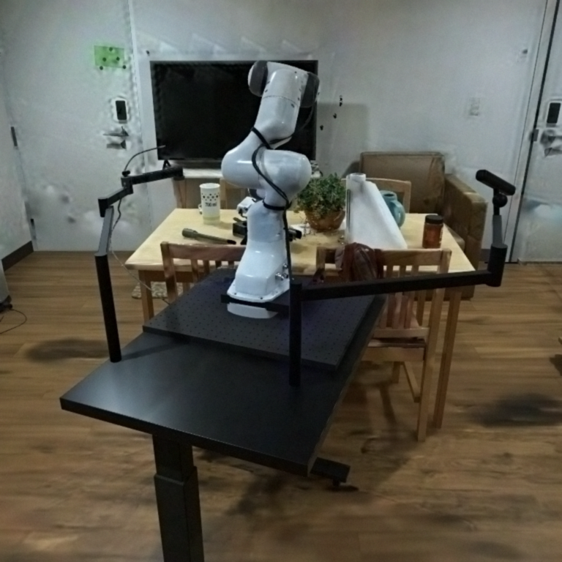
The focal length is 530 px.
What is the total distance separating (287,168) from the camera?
4.581 ft

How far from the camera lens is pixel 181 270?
78.30 inches

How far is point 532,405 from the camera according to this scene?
239.5 cm

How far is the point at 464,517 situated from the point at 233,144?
262.5 cm

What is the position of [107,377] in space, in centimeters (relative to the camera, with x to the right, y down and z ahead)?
(-40.7, 22.8, 125.0)

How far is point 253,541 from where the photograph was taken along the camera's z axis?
5.679 feet

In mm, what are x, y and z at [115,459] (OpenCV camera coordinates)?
(-649, 698, 2079)

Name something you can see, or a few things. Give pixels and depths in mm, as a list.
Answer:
- dining chair (394, 336): 1992 mm
- red cloth (356, 269): 1814 mm
- white container (211, 214): 2397 mm
- potted green plant (329, 216): 2267 mm

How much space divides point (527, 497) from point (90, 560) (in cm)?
150.4

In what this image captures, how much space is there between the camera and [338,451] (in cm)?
212.1

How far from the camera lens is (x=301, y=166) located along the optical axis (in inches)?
55.03

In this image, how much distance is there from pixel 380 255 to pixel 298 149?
194.5 cm

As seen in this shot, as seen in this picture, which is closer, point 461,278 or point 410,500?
point 461,278

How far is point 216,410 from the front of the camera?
3.729 ft

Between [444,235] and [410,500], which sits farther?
[444,235]

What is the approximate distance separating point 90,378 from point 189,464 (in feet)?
1.004

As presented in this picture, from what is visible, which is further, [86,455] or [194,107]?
[194,107]

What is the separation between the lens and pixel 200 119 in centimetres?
350.2
